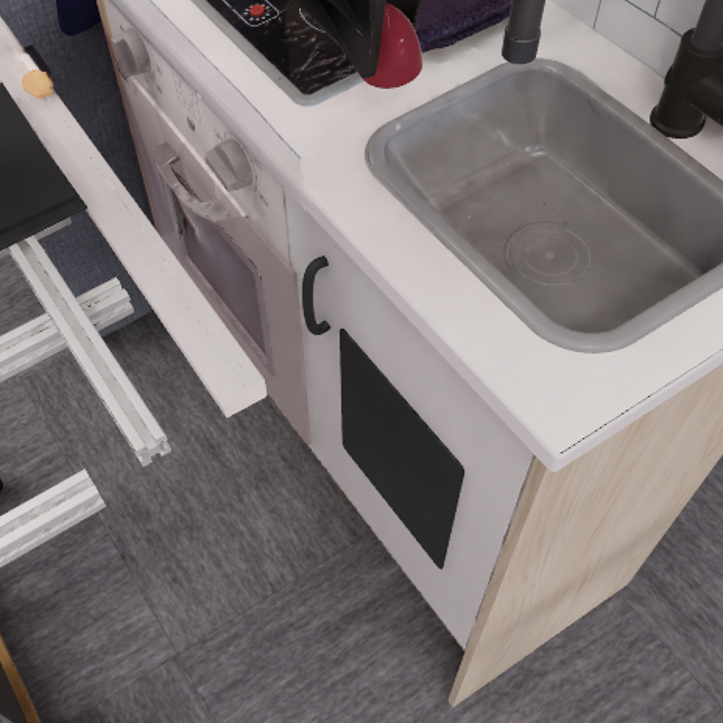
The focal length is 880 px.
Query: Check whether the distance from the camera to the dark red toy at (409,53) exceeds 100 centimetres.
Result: no
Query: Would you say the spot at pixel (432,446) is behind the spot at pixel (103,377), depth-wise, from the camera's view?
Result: yes
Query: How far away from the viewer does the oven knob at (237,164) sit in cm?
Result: 71.5 centimetres
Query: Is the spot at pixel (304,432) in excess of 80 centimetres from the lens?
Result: yes
